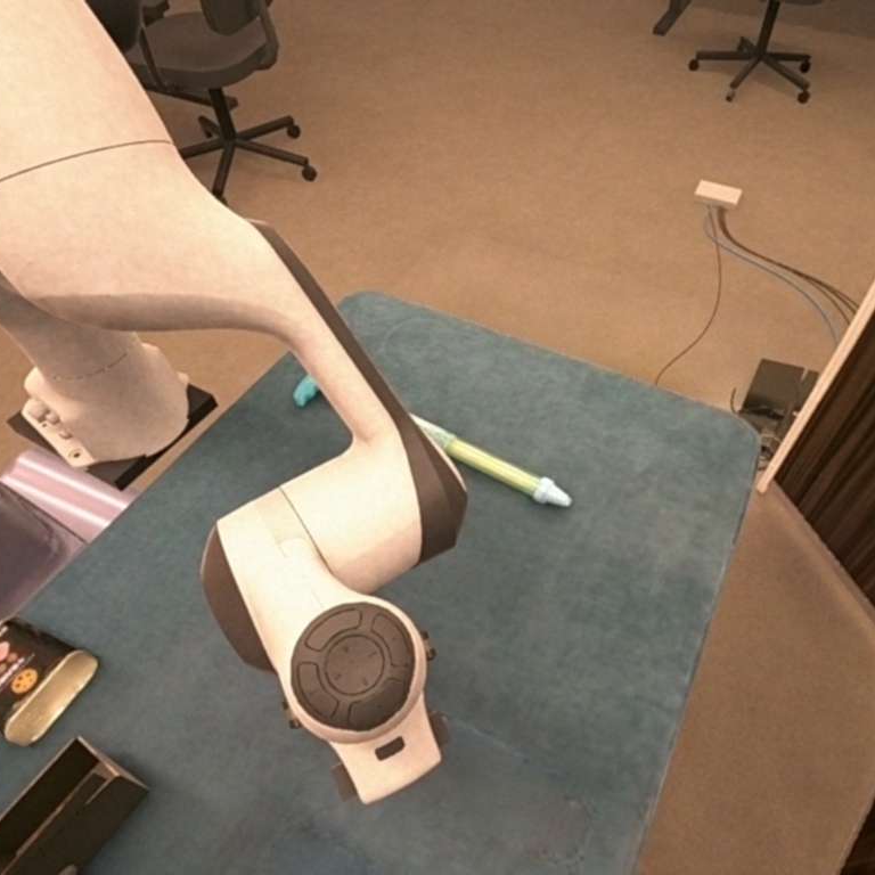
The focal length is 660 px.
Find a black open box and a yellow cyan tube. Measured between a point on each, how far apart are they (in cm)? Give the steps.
Black open box: at (81, 799), depth ≈ 52.6 cm
Yellow cyan tube: at (539, 488), depth ≈ 83.6 cm
Gap in the image plane ≈ 43.3 cm
Depth gap = 83.6 - 52.6 = 31.0 cm
Total distance = √(gap in the image plane² + depth gap²) = √(43.3² + 31.0²) = 53.3 cm
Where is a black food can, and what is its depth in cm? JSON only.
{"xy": [1, 678], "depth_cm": 64.7}
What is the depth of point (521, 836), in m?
0.622
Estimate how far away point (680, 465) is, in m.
0.904
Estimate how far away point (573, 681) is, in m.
0.715
